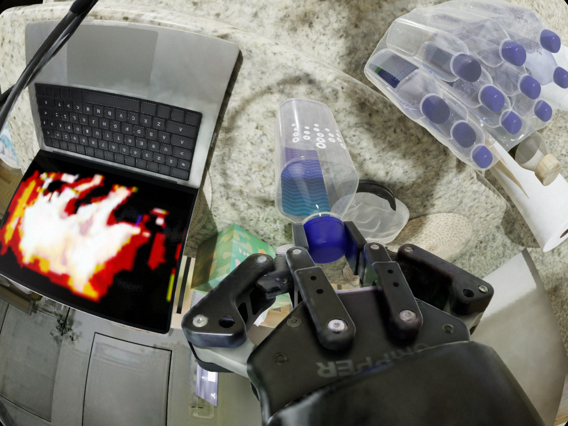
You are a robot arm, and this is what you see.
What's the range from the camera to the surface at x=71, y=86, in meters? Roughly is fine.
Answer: The depth is 0.20 m.
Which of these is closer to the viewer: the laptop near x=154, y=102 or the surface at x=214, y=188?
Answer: The laptop near x=154, y=102, by the look of it.
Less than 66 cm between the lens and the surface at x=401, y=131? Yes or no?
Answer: yes
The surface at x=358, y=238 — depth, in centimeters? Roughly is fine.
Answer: It's roughly 14 cm from the lens.
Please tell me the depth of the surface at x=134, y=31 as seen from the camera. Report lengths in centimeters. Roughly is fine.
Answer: 17 cm.
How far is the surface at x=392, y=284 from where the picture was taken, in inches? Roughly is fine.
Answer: Somewhere near 3 in.
